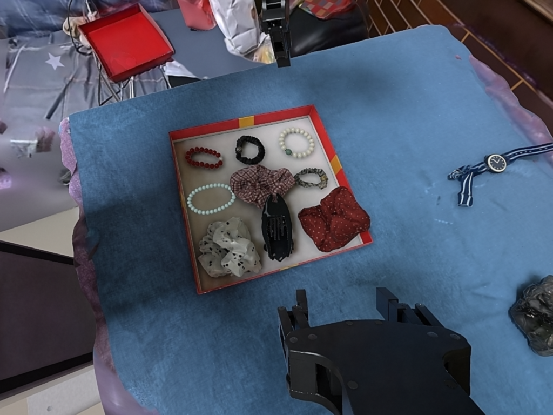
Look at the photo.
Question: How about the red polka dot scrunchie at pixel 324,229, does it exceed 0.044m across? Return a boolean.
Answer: True

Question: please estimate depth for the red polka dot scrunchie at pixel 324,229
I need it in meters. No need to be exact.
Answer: 0.36m

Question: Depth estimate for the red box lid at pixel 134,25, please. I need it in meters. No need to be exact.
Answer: 0.93m

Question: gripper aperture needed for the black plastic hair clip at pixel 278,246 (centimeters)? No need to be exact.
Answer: 5cm

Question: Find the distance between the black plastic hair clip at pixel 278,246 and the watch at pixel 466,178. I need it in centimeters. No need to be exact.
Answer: 38cm

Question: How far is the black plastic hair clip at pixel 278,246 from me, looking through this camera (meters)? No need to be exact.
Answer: 0.35m

